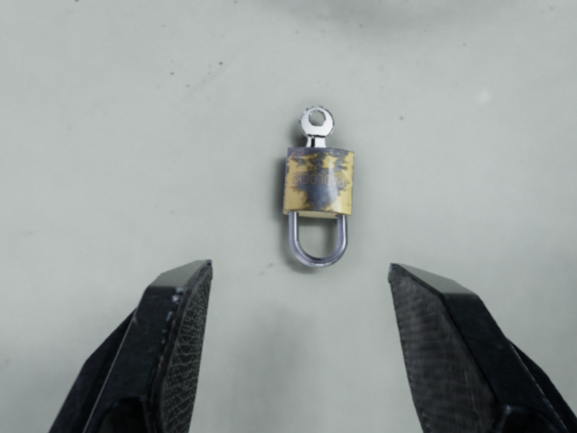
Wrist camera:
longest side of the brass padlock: 6 centimetres
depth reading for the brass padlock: 15 centimetres
